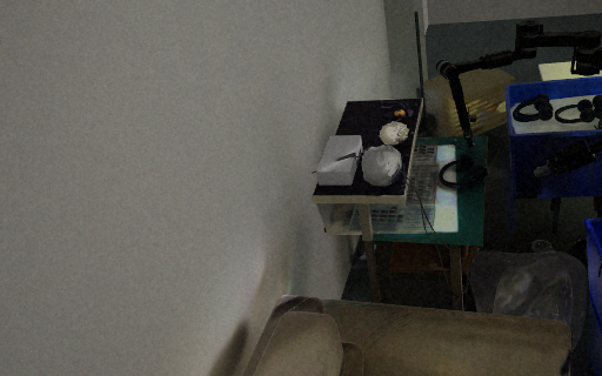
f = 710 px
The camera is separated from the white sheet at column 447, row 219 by 272 centimetres.
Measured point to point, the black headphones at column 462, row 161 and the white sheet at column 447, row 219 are 34 centimetres apart.
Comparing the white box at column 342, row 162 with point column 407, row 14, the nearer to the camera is the white box at column 342, row 162.
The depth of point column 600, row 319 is 268 centimetres.
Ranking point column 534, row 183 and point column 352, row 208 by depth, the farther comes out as point column 534, row 183.
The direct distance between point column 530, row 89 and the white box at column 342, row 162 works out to 140 centimetres.
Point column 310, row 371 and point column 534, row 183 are 174 centimetres apart.
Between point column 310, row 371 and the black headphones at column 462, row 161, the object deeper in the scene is the black headphones at column 462, row 161.
